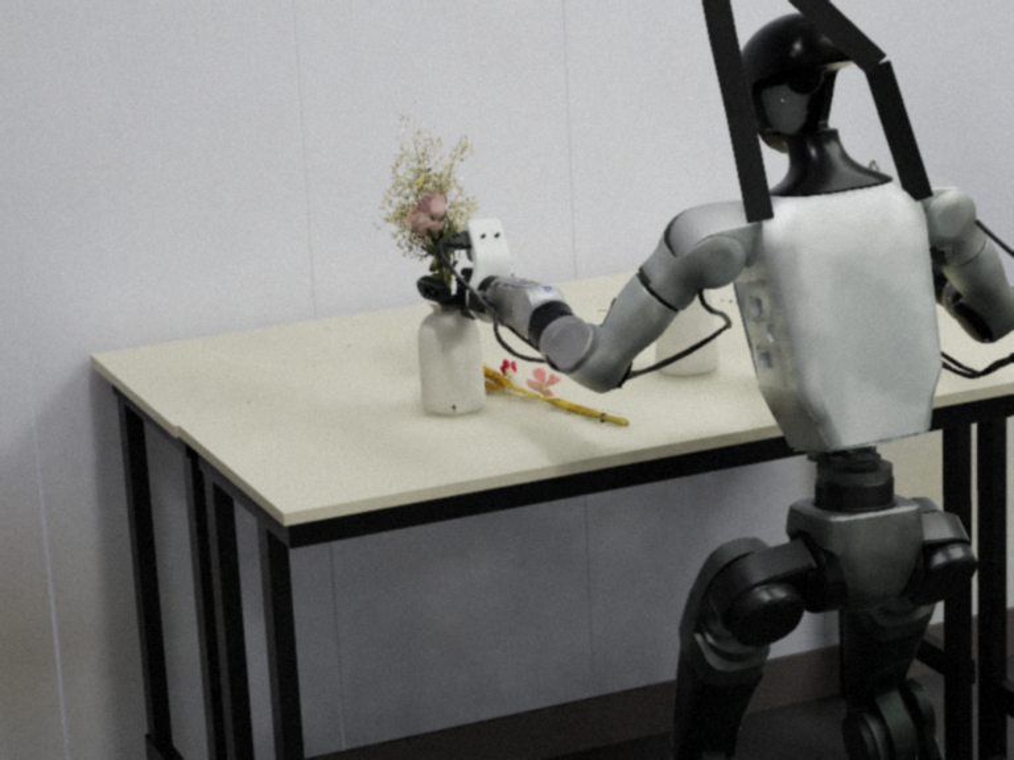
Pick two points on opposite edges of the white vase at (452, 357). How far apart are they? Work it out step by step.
Actual size: about 7.8 cm
Endpoints: (418, 360), (481, 355)
Size in pixels = sqrt((481 - 418)^2 + (360 - 355)^2) = 63 px
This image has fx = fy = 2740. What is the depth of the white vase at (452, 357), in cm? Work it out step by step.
Depth = focal length * actual size / size in pixels = 2740 * 7.8 / 63 = 339.2 cm
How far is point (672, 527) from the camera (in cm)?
418.8
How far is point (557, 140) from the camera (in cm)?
396.0
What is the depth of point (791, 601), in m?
3.023
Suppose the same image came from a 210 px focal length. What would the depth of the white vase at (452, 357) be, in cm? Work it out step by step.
Depth = focal length * actual size / size in pixels = 210 * 7.8 / 63 = 26.0 cm
